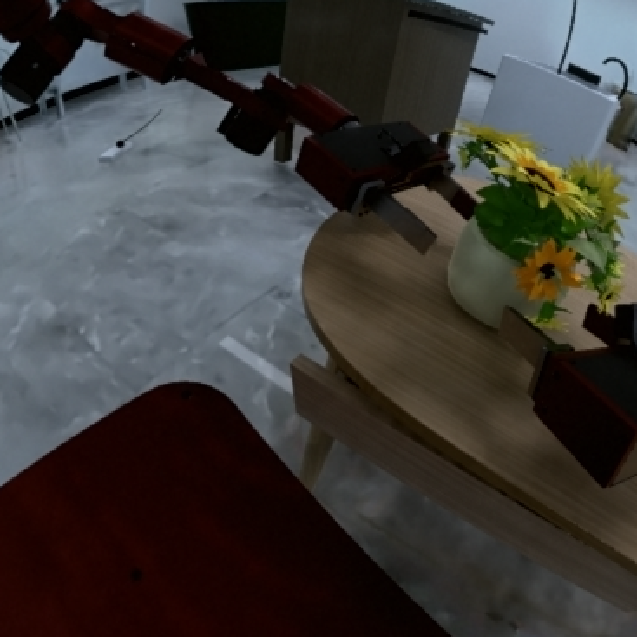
- sensor-to-potted sunflower plant at [533, 261] distance: 22 centimeters
- nearer the camera, the spot at [584, 492] or the spot at [153, 610]: The spot at [584, 492]
- camera depth of the spot at [537, 540]: 27 centimeters
- measured distance the potted sunflower plant at [533, 261] to the spot at [467, 394]: 12 centimeters
- distance camera to the spot at [467, 394]: 29 centimeters
